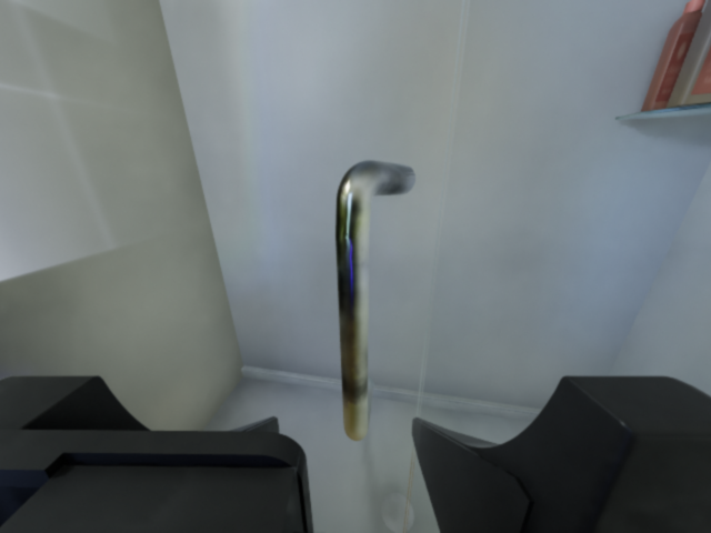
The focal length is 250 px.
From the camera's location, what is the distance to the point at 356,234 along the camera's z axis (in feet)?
0.43

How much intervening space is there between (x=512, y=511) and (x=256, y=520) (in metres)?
0.06

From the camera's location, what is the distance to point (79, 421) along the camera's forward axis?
4.0 centimetres

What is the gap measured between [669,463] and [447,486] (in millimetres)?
77

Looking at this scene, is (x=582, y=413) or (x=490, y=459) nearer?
(x=582, y=413)

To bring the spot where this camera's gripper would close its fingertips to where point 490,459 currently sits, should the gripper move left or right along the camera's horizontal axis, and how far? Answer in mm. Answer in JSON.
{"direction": "right", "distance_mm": 42}

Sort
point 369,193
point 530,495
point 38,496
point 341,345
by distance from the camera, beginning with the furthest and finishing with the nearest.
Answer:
point 341,345 > point 369,193 > point 530,495 > point 38,496

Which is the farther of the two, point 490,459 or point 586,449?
point 490,459

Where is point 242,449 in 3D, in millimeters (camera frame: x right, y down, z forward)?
(-14, 22, 30)

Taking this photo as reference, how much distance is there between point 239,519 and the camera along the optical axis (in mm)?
25

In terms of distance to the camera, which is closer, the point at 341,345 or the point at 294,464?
the point at 294,464

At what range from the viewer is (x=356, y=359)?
0.16 meters

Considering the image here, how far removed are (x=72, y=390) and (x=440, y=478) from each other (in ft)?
0.38

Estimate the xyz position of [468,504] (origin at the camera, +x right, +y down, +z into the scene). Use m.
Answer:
(0.033, 0.071, 0.078)

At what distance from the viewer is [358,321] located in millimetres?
152

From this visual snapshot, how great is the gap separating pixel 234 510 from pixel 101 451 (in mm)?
19

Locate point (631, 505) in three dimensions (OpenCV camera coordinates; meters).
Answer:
(0.041, 0.036, 0.041)

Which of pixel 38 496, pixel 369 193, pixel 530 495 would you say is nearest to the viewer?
pixel 38 496

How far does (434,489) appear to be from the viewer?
10.6 cm

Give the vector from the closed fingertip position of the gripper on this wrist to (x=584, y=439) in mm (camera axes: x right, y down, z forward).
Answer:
(43, -59, -96)

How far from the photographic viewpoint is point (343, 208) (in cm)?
12.7

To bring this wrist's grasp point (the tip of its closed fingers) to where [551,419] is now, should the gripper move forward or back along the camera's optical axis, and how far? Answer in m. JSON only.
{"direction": "back", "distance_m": 0.090}

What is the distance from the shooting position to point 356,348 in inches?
6.26

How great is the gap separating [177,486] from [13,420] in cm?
3.1

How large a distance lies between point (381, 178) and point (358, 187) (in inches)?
0.63

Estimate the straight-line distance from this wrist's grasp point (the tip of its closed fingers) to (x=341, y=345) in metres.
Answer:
0.04

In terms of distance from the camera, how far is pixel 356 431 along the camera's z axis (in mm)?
189
